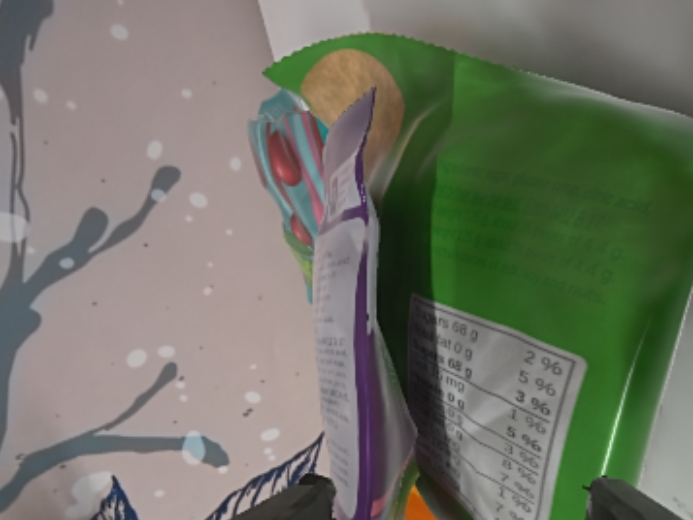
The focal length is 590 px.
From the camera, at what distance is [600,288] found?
9.8cm

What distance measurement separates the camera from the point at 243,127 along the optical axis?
0.46 meters

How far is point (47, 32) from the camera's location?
0.42 meters

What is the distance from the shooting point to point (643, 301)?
0.09 meters

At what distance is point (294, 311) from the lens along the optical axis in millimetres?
491

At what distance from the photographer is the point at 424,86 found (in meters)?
0.16

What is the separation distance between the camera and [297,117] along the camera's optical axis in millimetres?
242

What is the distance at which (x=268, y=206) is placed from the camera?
473 mm

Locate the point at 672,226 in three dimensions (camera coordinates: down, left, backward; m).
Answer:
(-0.005, -0.055, -0.091)

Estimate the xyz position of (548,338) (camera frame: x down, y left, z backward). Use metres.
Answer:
(0.015, -0.041, -0.107)

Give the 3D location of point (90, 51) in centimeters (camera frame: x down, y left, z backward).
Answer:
(-11.4, 13.9, -43.1)

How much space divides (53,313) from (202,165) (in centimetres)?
14.3

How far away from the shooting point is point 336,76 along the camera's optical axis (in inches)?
7.54

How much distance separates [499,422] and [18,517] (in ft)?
1.55
